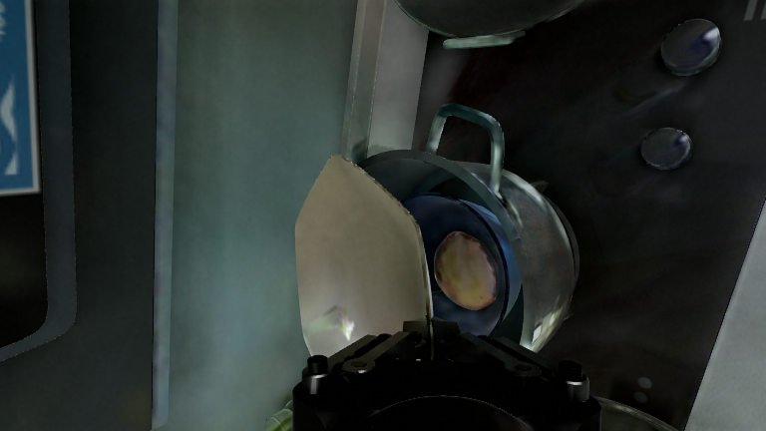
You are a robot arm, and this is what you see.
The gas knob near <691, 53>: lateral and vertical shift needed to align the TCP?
0.242 m to the right and 0.208 m up.

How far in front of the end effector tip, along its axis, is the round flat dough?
~0.196 m.

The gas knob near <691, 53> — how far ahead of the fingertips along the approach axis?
~0.139 m.

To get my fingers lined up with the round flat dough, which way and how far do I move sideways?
0.063 m to the right.

